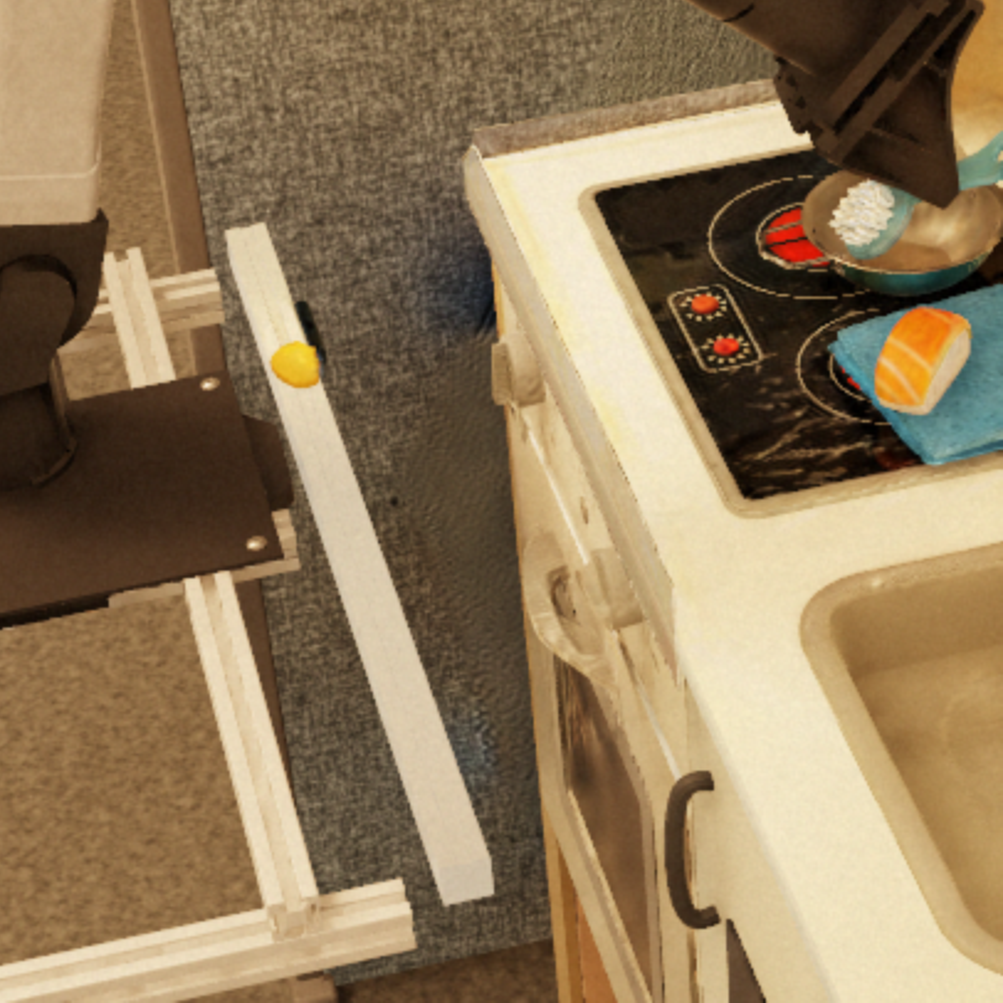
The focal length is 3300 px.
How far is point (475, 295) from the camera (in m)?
1.917
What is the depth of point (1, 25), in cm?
133.9
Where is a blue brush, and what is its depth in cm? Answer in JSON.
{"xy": [873, 226], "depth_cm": 155.5}
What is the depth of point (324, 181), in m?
1.859
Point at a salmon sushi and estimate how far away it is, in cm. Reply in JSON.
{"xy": [915, 349], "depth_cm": 147.2}
